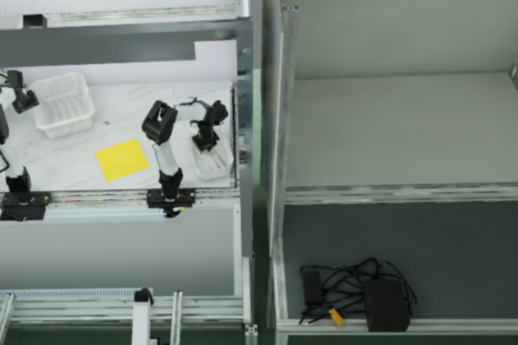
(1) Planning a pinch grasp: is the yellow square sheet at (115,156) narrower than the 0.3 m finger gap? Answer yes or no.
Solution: Yes.
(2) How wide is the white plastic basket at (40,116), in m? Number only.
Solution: 0.27
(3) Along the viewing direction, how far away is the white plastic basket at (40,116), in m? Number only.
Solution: 2.45
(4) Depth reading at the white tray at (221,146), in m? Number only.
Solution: 2.34
